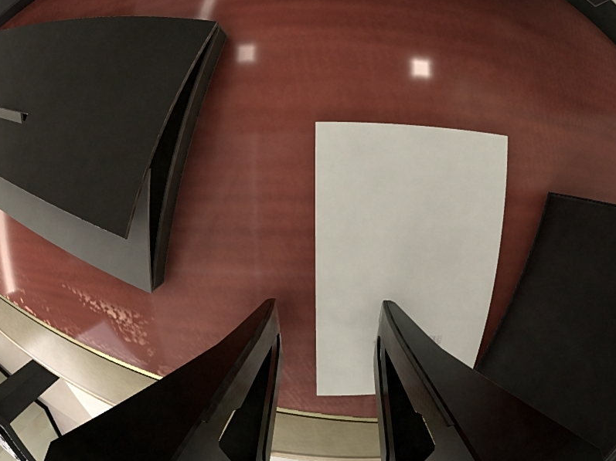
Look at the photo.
Looking at the image, does pixel <106, 47> sit to the right of the end effector? Yes or no? No
How far left/right, up/down and in/out from the fingertips is pixel <191, 113> (centimetres)? No need to be exact. 4 cm to the left, 7 cm up and 2 cm forward
Does pixel <322, 217> lie closer than 4.5 cm to the tips of the claw? Yes or no? Yes
Is it an upward or downward move in the gripper's image to point at pixel <106, 47>? Up
